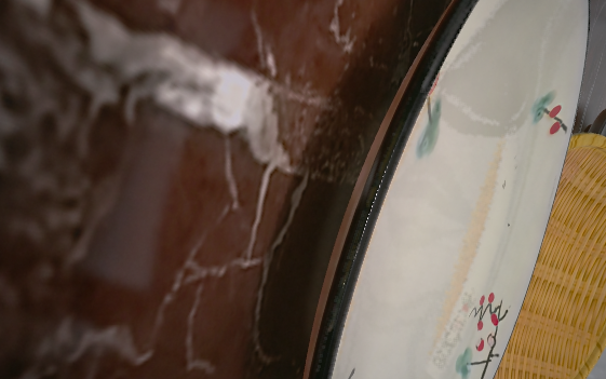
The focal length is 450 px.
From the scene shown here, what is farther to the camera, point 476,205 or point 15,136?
point 476,205

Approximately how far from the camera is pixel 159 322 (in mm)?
71

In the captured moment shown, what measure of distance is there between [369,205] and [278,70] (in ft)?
0.094

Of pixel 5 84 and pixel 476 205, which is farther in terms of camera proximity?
pixel 476 205

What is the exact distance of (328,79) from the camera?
0.089 metres

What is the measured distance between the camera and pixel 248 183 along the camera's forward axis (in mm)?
79

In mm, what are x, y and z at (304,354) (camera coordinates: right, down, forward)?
(0, 41, 112)

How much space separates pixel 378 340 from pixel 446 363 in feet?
0.286

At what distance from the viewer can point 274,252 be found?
9.1cm

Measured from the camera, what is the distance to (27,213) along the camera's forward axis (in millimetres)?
51

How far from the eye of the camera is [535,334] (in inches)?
11.20

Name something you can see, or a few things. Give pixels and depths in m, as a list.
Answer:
- cream plate [509,134]: 0.173 m

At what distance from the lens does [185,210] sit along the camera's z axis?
6.9 cm

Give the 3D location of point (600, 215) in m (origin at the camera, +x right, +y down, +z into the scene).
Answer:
(0.191, 0.017, 0.290)

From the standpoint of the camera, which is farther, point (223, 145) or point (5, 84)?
point (223, 145)

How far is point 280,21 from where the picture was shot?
7.4 centimetres

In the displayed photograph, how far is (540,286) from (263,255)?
0.823 ft
